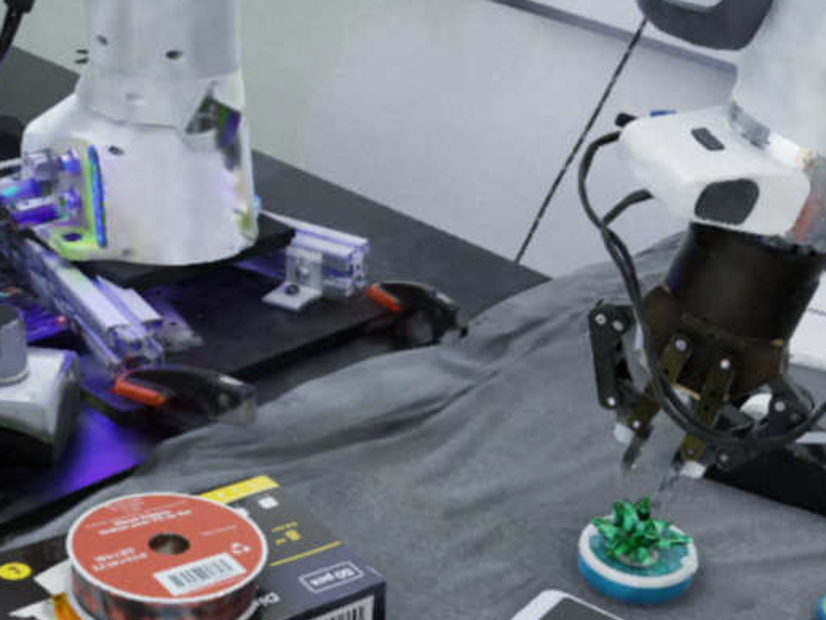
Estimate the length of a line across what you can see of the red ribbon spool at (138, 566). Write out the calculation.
True span ≈ 9.0 cm
Opposite edges: (72, 562), (258, 575)
Apparent span = √((258 − 72)² + (575 − 562)²) = 186 px
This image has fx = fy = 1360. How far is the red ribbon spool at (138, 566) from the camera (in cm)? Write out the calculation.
Depth = focal length × true span ÷ apparent span = 1360 × 9.0 ÷ 186 = 65.8 cm
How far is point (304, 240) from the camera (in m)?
1.139
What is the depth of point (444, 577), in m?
0.857
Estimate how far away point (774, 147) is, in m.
0.638
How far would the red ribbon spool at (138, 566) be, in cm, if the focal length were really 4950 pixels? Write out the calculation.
Depth = focal length × true span ÷ apparent span = 4950 × 9.0 ÷ 186 = 239.5 cm
